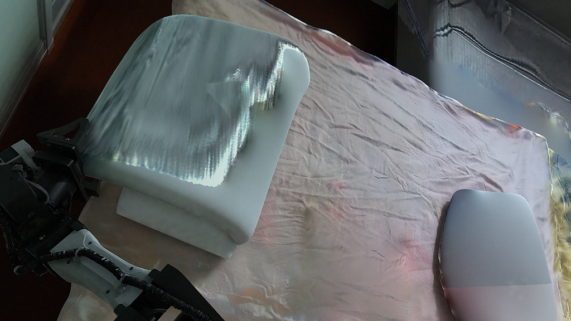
| camera-to-pillow at 499,236 distance (millimetres) | 1132 |
| the point at 225,97 depth (from camera) (millimetres) | 777 |
| the pale folded quilt at 203,121–the point at 225,97 distance (millimetres) | 65 |
| depth offset the crumpled patterned blanket at 563,205 relative to the pale folded quilt at 203,121 (millimetres) | 669 |
| further back: the point at 258,161 or the point at 526,146 | point at 526,146 |
| straight-line distance the crumpled patterned blanket at 563,205 to the point at 248,49 (millimetres) | 1226 |
| distance from camera to the point at 198,25 (millimetres) | 835 |
